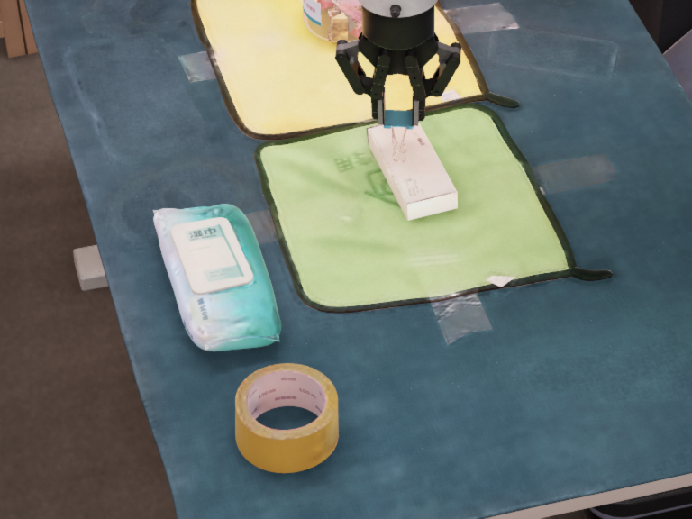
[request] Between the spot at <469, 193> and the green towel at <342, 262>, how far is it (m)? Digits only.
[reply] 0.17
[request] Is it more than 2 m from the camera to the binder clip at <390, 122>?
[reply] yes
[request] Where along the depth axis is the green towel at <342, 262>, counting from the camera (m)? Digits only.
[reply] 2.28
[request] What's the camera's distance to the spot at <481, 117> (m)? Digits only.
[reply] 2.45
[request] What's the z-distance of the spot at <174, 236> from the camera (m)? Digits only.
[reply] 2.24
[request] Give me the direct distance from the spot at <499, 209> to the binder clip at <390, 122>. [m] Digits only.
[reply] 0.15
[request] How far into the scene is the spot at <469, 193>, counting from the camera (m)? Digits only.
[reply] 2.36
